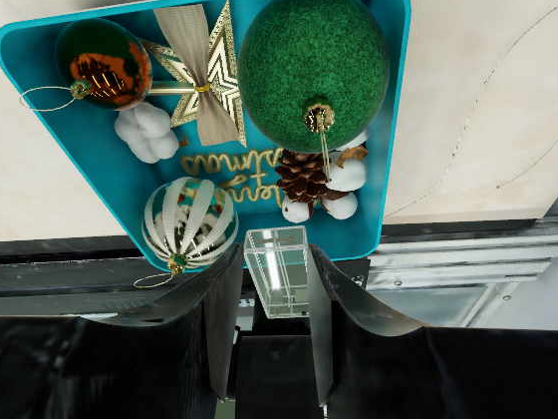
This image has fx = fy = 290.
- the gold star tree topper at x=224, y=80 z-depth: 187 mm
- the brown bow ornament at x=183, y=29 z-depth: 163 mm
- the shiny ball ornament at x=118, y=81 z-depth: 153 mm
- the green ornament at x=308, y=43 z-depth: 114 mm
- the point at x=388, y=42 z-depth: 141 mm
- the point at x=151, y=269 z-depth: 348 mm
